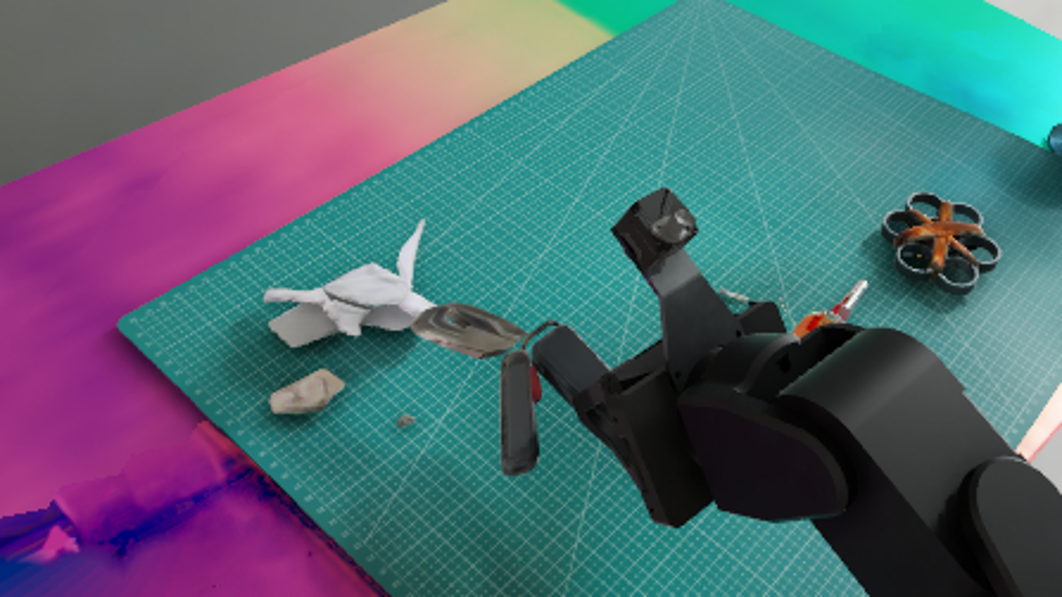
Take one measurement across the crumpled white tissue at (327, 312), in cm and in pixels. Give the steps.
Real span ≈ 8.8 cm
Edges: (278, 335), (412, 274)
Span in the image = √((412 − 278)² + (335 − 274)²) = 147 px
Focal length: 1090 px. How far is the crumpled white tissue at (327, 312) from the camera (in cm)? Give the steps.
Depth = focal length × real span ÷ span in the image = 1090 × 8.8 ÷ 147 = 65.3 cm
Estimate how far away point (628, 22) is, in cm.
96.6
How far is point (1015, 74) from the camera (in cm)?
96.1
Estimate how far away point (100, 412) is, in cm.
61.6
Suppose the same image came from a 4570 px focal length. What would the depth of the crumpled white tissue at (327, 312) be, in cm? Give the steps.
Depth = focal length × real span ÷ span in the image = 4570 × 8.8 ÷ 147 = 273.6 cm
